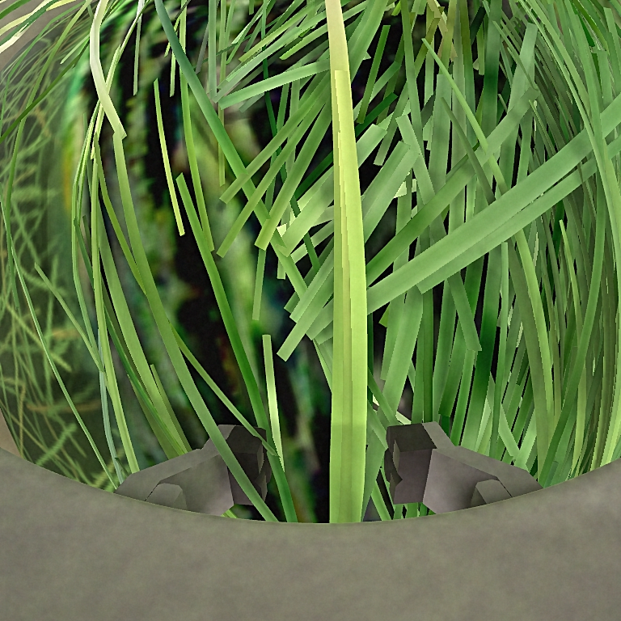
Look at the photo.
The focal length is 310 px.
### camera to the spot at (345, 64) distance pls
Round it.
7 cm

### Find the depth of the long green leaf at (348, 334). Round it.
8 cm

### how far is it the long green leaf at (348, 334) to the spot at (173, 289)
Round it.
5 cm

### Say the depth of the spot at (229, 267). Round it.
9 cm

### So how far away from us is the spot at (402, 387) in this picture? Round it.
9 cm

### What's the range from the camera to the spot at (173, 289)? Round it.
9 cm

